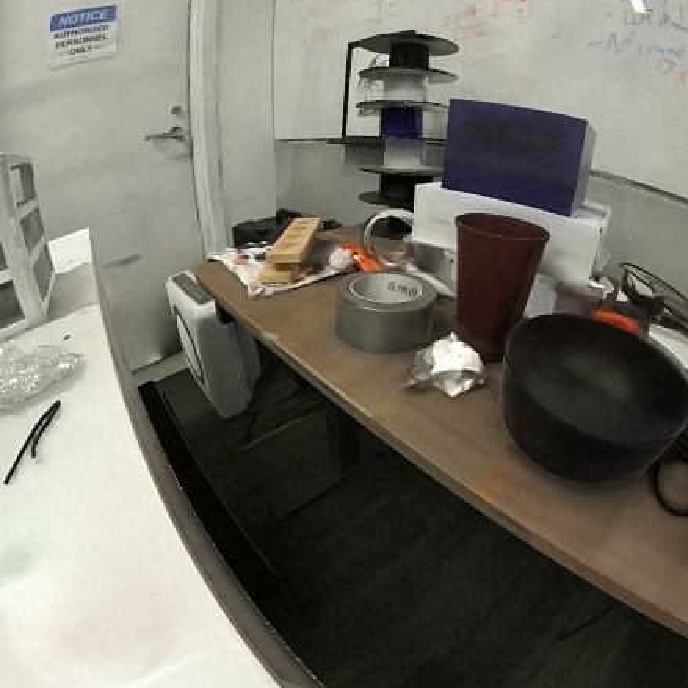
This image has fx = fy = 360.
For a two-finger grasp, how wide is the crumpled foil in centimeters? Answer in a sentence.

I'd estimate 5.5 centimeters.

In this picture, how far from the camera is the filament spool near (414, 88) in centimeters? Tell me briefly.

Depth: 57.4 centimeters.

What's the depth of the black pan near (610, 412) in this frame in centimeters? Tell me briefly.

Estimated at 28.3 centimeters.

